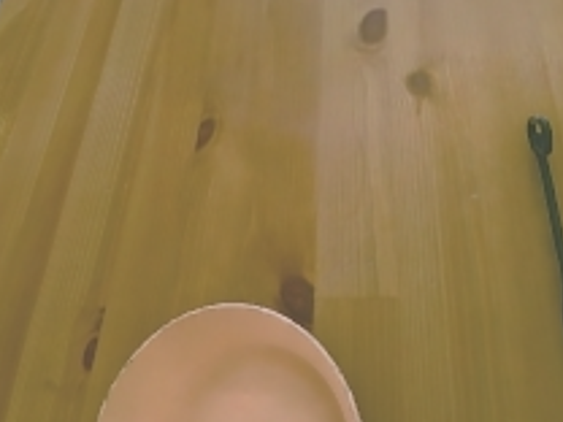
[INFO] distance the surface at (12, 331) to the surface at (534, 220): 33.6 cm
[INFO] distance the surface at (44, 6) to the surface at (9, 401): 36.6 cm
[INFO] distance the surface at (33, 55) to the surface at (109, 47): 9.0 cm
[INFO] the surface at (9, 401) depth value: 31.3 cm
